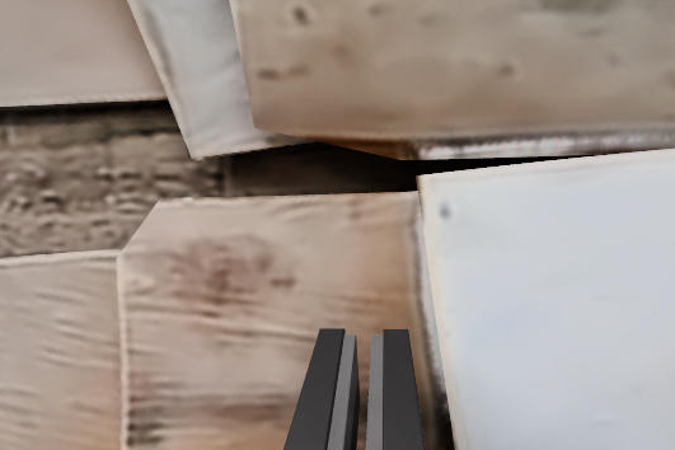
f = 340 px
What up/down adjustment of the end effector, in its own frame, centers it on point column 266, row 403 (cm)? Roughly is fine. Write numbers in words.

Two centimetres down

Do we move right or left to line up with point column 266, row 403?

Left

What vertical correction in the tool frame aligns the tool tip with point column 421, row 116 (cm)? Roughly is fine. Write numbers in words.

Six centimetres up

